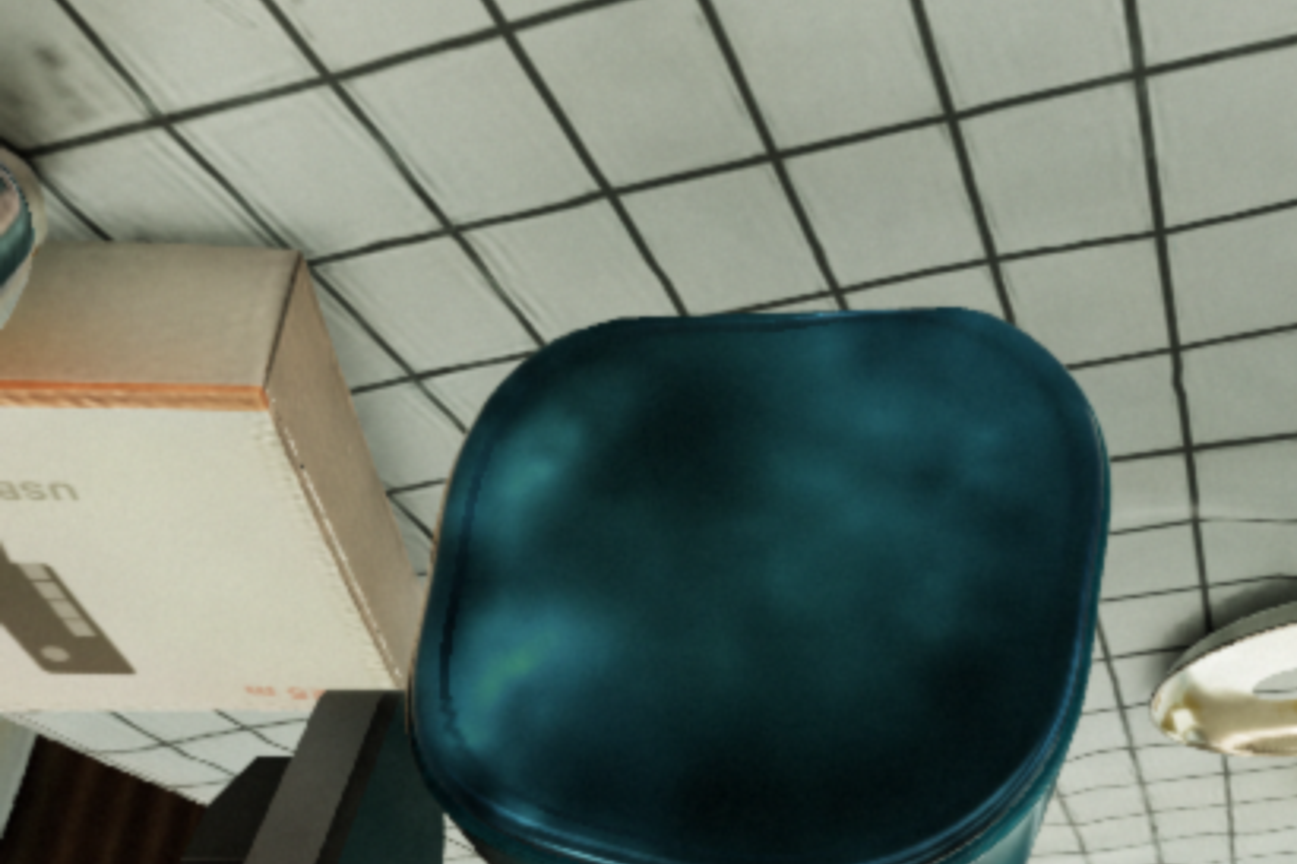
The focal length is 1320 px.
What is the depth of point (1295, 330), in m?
0.328
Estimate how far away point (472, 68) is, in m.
0.256
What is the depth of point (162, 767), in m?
0.563
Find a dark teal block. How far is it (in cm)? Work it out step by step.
Location: (877, 707)
Edges: (415, 641), (1059, 770)
Size in the image = √((1059 - 415)² + (770 - 641)²) = 657 px
True size ≈ 4.5 cm
Depth = focal length · true size / size in the image = 1320 · 4.5 / 657 = 9.0 cm
